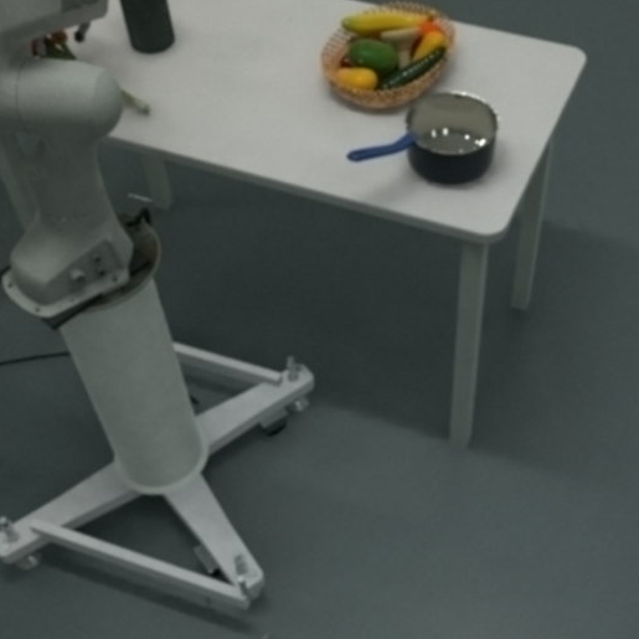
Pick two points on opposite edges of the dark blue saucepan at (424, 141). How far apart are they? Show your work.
Physical size ≈ 15.9 cm
Opposite edges: (416, 173), (437, 93)
Size in the image = √((437 − 416)² + (173 − 93)²) = 83 px
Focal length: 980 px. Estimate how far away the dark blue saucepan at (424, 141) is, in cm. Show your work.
Depth = focal length × physical size / size in the image = 980 × 15.9 / 83 = 187.7 cm
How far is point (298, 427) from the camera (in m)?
2.365
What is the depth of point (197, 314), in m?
2.589
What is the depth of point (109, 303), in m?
1.634
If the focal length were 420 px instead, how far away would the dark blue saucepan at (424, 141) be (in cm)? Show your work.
Depth = focal length × physical size / size in the image = 420 × 15.9 / 83 = 80.5 cm
